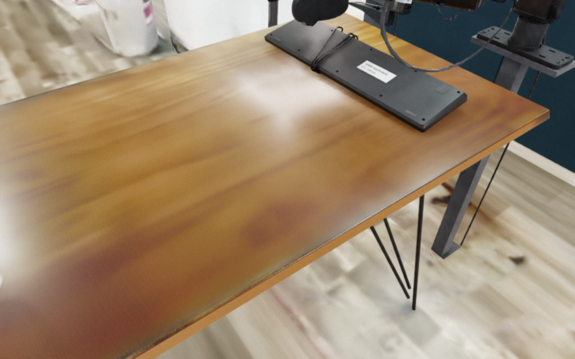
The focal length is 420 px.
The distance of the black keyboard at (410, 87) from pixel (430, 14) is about 1.43 meters.
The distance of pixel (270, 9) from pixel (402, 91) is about 1.62 meters.
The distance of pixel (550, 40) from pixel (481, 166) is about 0.82 meters.
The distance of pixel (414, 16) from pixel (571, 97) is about 0.81 meters.
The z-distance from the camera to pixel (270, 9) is 2.17 meters.
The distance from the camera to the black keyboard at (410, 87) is 0.77 meters.
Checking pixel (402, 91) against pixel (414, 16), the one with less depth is pixel (402, 91).
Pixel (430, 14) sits 1.97 meters from the camera.
